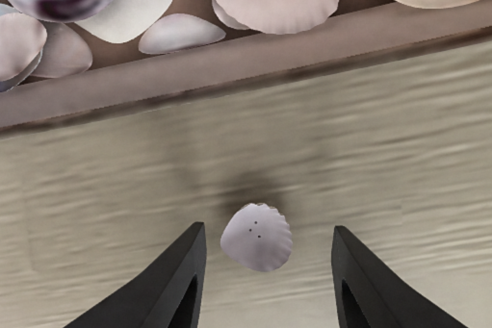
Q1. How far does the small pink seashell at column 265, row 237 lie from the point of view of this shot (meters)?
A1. 0.119 meters

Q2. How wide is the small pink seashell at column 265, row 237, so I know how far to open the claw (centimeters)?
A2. 2.4 centimeters

